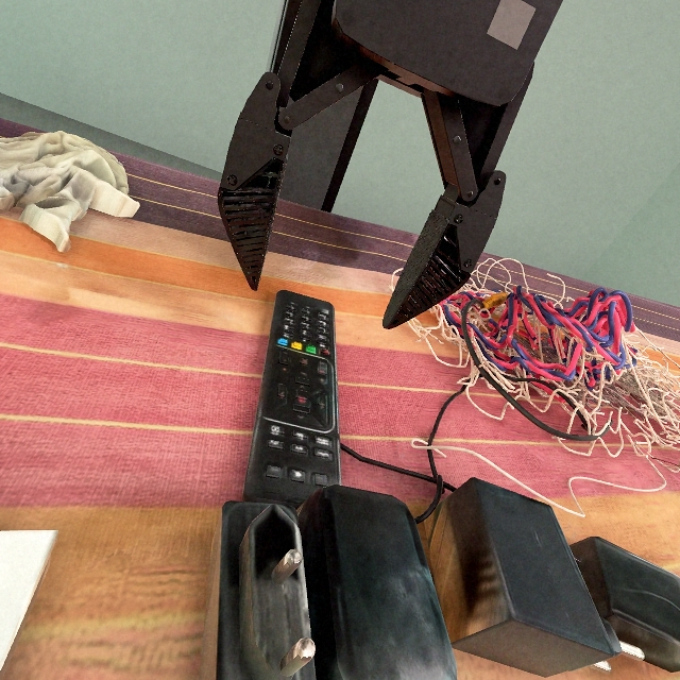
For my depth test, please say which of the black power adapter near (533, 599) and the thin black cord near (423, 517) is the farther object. The thin black cord
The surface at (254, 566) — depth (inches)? ~5 inches
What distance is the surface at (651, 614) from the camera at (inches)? ~7 inches
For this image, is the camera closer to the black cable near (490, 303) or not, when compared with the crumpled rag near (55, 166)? No
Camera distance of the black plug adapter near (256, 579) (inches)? ~5 inches
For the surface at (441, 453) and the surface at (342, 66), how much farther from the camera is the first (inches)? ~3 inches
